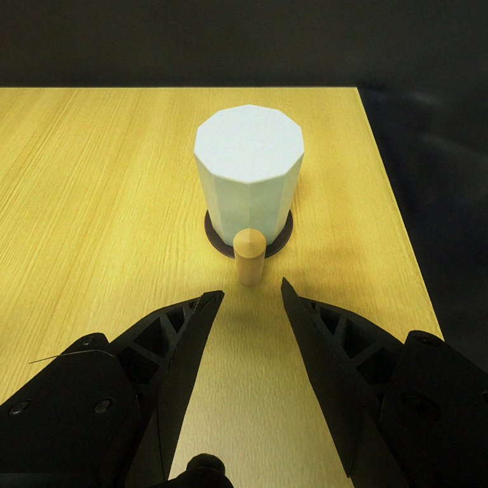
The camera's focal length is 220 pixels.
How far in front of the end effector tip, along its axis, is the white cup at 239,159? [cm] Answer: 4.2 cm
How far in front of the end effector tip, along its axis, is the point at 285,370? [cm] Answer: 4.0 cm
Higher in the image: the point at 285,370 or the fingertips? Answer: the fingertips
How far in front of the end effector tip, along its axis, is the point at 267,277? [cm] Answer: 9.2 cm
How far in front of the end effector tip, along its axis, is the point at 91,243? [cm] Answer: 11.9 cm
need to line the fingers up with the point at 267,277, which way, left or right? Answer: right
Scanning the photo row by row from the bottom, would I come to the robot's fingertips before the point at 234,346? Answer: no
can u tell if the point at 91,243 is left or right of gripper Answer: left
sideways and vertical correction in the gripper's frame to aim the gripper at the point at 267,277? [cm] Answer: 2.0 cm right, 3.0 cm down
